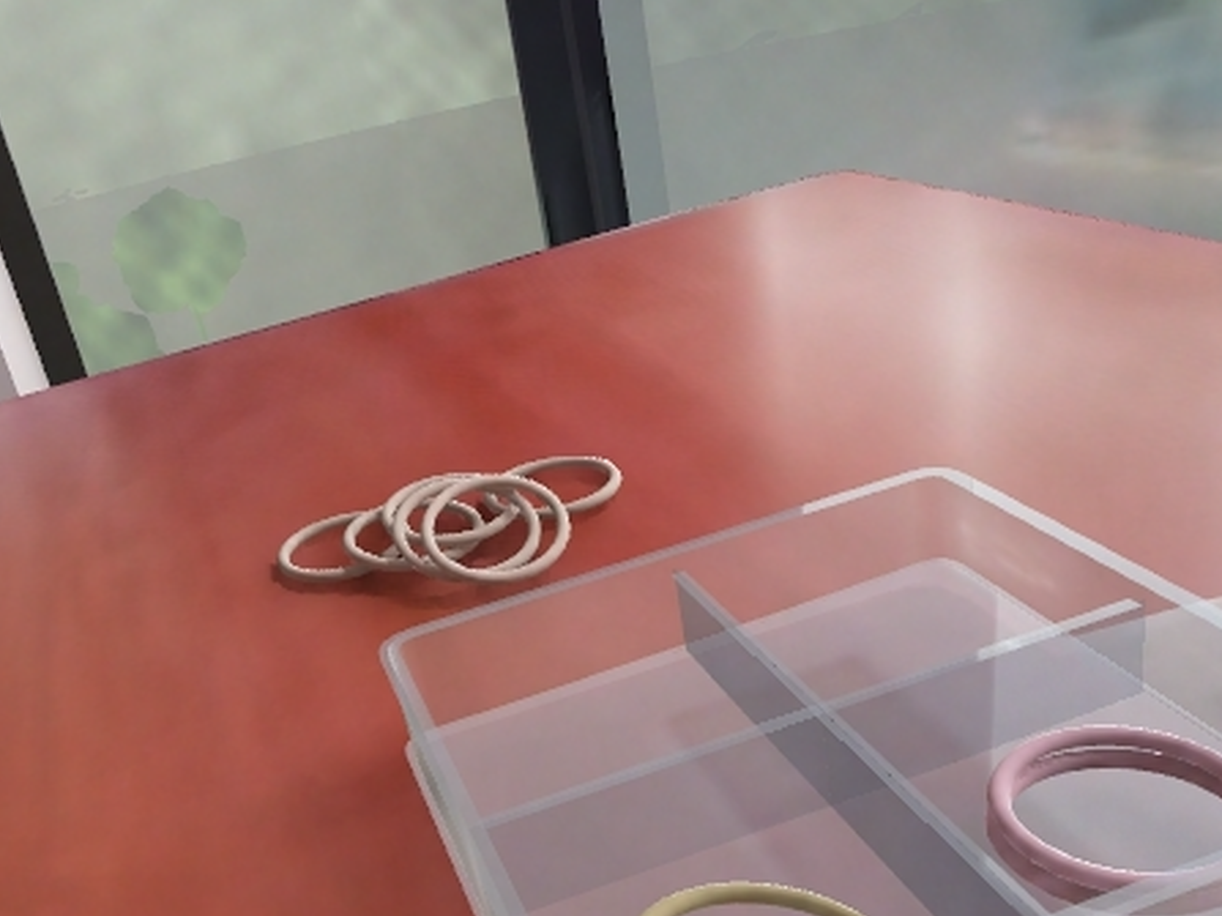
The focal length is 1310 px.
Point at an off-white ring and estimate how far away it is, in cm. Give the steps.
Pixel: (433, 512)
Opposite edges: (421, 530), (568, 530)
Span in pixels = 568 - 421 = 147 px
Physical span ~ 2.0 cm
Depth = focal length * physical span / span in pixels = 1310 * 2.0 / 147 = 17.8 cm
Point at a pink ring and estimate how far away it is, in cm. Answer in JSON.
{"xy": [1040, 775], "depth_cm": 11.2}
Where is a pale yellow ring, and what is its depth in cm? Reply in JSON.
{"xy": [835, 914], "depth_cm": 10.2}
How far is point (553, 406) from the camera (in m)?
0.23
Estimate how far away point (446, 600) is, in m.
0.17
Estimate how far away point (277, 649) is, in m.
0.17
